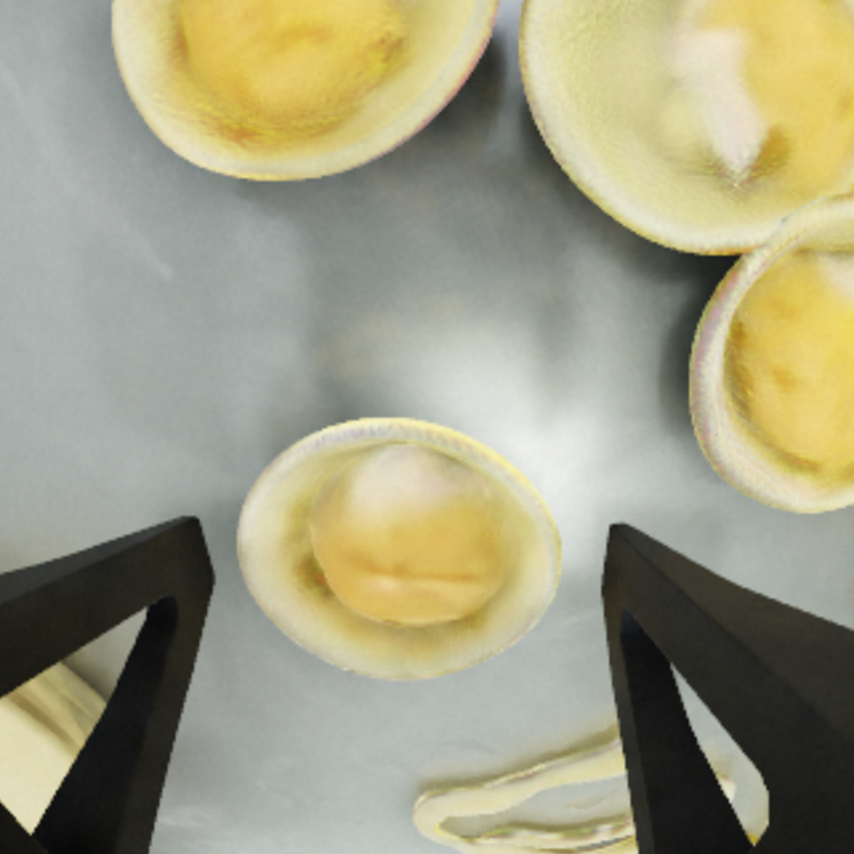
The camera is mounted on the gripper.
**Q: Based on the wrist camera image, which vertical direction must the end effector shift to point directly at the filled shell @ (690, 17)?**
In the picture, up.

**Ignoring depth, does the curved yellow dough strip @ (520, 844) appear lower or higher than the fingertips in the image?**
The curved yellow dough strip @ (520, 844) is lower in the image.

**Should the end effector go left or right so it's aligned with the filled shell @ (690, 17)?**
I'd say right.

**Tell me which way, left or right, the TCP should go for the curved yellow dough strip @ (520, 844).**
Going by the photo, right.

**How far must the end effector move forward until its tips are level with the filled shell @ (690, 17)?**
Roughly 0.4 inches ahead of the tips.

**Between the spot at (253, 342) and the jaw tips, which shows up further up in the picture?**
In the picture, the spot at (253, 342) appears further up.

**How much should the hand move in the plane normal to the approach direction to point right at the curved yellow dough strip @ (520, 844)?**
Go 1.0 inches to the right and 5.2 inches down.

